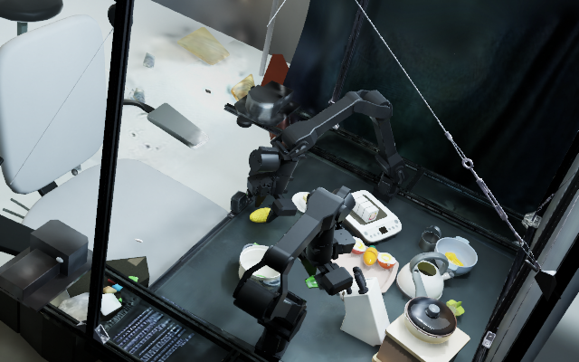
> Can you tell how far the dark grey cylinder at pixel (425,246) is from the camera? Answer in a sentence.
The dark grey cylinder at pixel (425,246) has a depth from the camera of 2.0 meters.
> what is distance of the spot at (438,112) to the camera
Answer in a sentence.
The distance from the camera to the spot at (438,112) is 2.3 meters.
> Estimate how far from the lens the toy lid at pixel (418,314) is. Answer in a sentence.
From the viewpoint of this photo, the toy lid at pixel (418,314) is 1.6 meters away.
